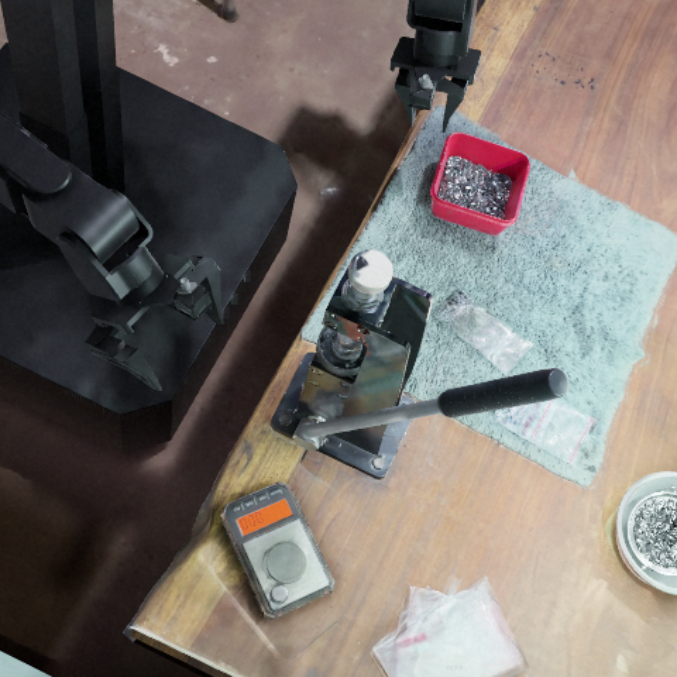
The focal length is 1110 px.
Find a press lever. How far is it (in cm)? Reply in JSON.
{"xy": [554, 381], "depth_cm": 92.4}
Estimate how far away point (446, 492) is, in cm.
131.7
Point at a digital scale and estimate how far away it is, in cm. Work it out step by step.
Location: (278, 535)
Opposite edges: (250, 493), (302, 604)
Apparent span = sqrt((302 - 250)**2 + (604 - 493)**2) = 123 px
Real span ~ 13.7 cm
Distance = focal length * real span / apparent span = 1110 * 13.7 / 123 = 123.6 cm
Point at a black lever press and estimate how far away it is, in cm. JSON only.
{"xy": [354, 380], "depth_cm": 116.7}
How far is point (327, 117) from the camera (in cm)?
241.7
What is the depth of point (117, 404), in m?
1.819
